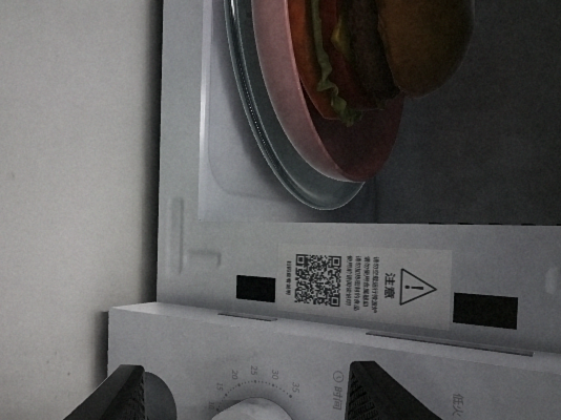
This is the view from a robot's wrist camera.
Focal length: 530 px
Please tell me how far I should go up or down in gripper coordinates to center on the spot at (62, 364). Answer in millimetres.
down 68
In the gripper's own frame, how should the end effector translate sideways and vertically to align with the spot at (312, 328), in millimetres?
right 28, down 31
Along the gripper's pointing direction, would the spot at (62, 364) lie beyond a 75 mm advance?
yep
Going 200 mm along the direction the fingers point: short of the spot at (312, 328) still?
nope
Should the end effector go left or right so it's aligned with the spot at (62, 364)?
left
